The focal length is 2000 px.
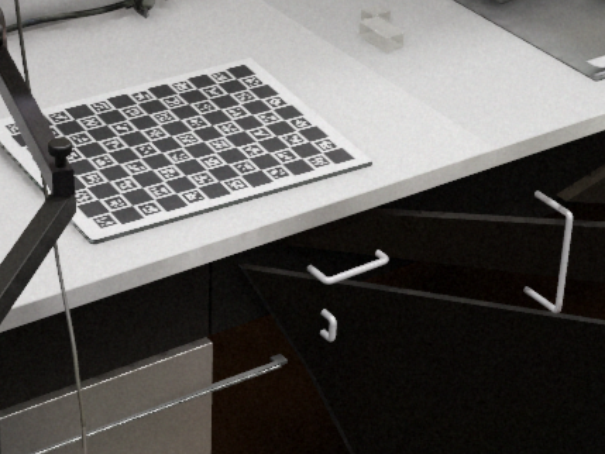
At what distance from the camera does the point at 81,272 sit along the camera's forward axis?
89.60 inches

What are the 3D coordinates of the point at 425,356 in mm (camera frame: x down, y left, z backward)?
(172, -164, -2675)

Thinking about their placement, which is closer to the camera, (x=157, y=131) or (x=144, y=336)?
(x=144, y=336)

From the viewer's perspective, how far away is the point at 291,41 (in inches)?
110.78

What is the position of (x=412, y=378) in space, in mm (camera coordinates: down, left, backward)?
(203, -147, -2681)

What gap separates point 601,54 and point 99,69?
27.59 inches

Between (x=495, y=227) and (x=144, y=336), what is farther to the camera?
(x=495, y=227)

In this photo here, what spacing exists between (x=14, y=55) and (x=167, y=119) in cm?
30.3

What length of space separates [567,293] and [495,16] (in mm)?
439

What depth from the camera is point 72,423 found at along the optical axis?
235.6cm

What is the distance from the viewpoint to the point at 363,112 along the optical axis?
8.657 feet

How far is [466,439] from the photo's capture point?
281.0 centimetres

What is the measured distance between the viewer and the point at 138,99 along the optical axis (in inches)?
102.42

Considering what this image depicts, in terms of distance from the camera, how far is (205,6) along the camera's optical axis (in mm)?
2905

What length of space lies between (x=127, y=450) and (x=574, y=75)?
82.4 centimetres

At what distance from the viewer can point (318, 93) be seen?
267.9cm

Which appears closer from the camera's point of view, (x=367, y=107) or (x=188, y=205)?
(x=188, y=205)
